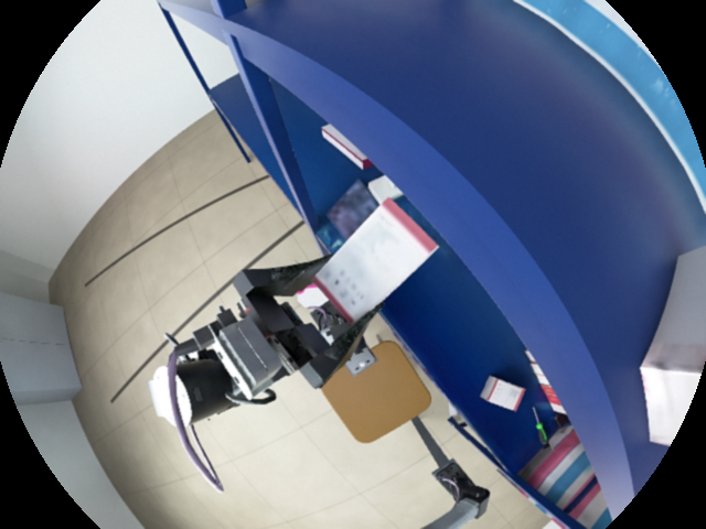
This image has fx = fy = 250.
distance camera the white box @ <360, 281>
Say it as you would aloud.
twenty-six centimetres
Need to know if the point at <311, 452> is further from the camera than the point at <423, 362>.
yes
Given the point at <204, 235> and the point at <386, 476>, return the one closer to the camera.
the point at <386, 476>
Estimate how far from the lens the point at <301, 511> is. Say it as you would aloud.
one hundred five centimetres
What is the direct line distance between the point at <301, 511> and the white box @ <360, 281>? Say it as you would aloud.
one hundred eighty-two centimetres
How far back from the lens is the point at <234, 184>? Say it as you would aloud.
one hundred sixty-one centimetres
